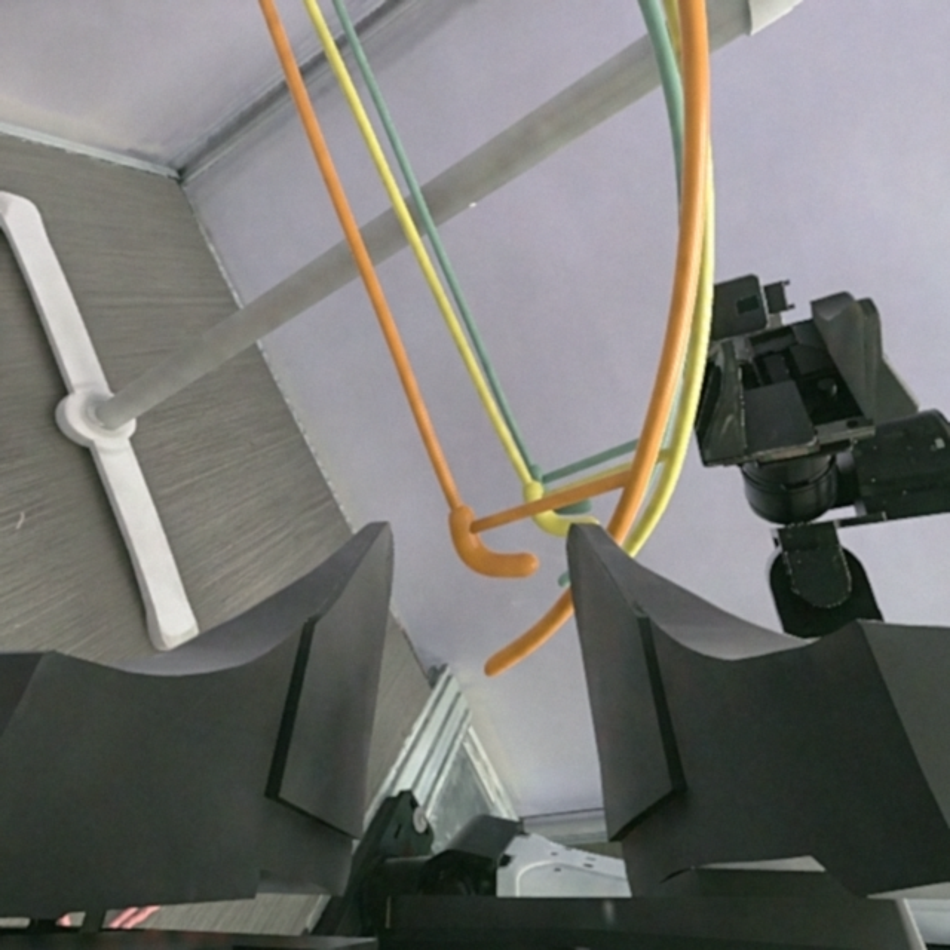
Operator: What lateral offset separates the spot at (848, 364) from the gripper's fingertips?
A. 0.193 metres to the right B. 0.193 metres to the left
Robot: A
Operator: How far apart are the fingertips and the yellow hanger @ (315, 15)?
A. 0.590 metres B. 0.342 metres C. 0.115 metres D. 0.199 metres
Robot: D
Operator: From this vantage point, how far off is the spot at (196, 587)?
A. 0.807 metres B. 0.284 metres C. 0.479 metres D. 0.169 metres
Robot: C
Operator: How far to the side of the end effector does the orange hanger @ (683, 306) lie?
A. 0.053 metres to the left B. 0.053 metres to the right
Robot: B
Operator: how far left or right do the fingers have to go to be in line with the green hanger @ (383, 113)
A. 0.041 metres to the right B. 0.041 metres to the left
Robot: B
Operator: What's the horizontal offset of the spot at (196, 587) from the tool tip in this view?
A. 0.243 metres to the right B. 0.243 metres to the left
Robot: B
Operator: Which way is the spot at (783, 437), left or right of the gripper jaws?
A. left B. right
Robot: B
